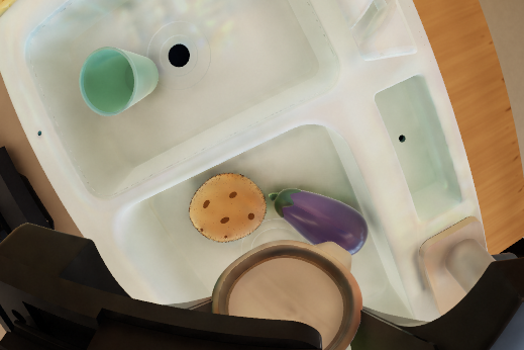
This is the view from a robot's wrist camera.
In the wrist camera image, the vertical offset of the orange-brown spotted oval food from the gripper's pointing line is 0.8 cm up.
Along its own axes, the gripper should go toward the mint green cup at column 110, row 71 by 12.1 cm left and 10.3 cm up.
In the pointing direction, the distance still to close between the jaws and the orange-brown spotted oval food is 7.8 cm.
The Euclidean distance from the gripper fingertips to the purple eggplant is 8.1 cm.
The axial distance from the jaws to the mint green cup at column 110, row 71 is 8.9 cm.
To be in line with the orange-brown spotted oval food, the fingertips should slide 3.0 cm left.
